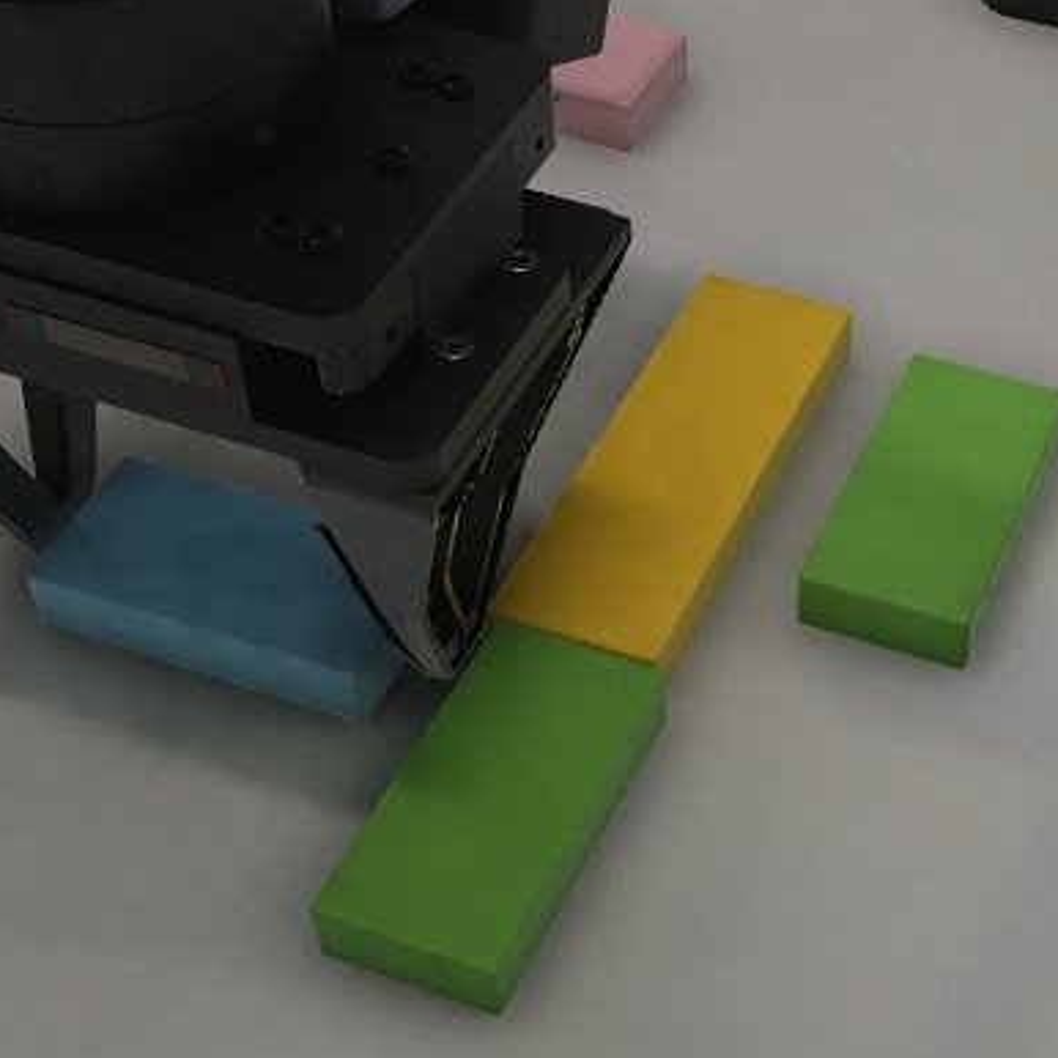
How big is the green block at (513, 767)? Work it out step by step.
True size ~ 6.3 cm
Edge pixels: (394, 981), (581, 647)
Size in pixels = sqrt((581 - 394)**2 + (981 - 647)**2) = 383 px
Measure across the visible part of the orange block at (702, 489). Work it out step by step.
True size ~ 3.3 cm
Edge pixels: (601, 433), (759, 521)
Size in pixels = sqrt((759 - 601)**2 + (521 - 433)**2) = 181 px
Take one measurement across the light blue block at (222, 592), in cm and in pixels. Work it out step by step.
True size ~ 3.3 cm
Edge pixels: (198, 671), (254, 494)
Size in pixels = sqrt((254 - 198)**2 + (671 - 494)**2) = 186 px
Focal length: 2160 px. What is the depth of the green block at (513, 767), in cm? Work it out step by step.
Distance from the camera = focal length * true size / size in pixels = 2160 * 6.3 / 383 = 35.5 cm
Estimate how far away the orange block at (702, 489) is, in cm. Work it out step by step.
Distance from the camera = focal length * true size / size in pixels = 2160 * 3.3 / 181 = 39.4 cm
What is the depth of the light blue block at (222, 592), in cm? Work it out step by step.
Distance from the camera = focal length * true size / size in pixels = 2160 * 3.3 / 186 = 38.3 cm
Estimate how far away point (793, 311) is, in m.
0.415
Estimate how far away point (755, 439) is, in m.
0.391
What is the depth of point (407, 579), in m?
0.317
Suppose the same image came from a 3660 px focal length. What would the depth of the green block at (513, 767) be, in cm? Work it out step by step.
Distance from the camera = focal length * true size / size in pixels = 3660 * 6.3 / 383 = 60.2 cm
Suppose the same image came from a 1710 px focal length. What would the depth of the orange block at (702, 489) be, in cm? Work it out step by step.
Distance from the camera = focal length * true size / size in pixels = 1710 * 3.3 / 181 = 31.2 cm
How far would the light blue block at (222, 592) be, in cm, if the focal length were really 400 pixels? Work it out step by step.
Distance from the camera = focal length * true size / size in pixels = 400 * 3.3 / 186 = 7.1 cm
